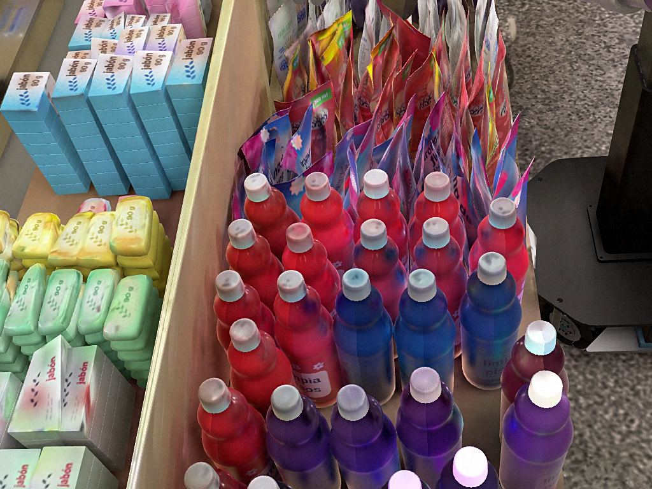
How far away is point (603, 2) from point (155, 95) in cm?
72.6

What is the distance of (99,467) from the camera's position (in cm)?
99.0

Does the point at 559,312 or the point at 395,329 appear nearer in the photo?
the point at 395,329

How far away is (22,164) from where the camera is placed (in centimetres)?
274.5

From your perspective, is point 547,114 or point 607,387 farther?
point 547,114

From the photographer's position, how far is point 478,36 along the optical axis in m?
1.373

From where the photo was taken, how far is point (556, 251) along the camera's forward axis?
6.193 feet

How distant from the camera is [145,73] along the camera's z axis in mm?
1200

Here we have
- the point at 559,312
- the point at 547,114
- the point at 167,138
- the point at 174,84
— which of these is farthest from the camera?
the point at 547,114

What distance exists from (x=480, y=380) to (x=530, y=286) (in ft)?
0.623

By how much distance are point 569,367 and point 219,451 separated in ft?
4.411

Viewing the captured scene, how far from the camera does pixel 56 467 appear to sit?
94.3 centimetres

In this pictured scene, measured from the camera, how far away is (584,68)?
2.637m

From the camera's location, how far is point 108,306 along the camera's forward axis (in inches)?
40.63

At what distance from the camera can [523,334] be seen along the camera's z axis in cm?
109.9

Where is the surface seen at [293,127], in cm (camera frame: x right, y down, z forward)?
(-5.2, -18.5, 121.8)

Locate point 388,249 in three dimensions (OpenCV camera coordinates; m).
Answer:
(0.076, 0.006, 0.940)

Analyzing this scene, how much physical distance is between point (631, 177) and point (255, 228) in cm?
95.5

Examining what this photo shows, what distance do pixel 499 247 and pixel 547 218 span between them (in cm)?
108.1

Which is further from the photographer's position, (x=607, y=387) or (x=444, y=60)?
(x=607, y=387)

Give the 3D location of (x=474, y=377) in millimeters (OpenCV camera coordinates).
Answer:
(198, 178, 1035)

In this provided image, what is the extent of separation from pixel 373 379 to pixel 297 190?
294 mm

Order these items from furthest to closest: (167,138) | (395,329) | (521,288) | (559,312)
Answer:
(559,312)
(167,138)
(521,288)
(395,329)
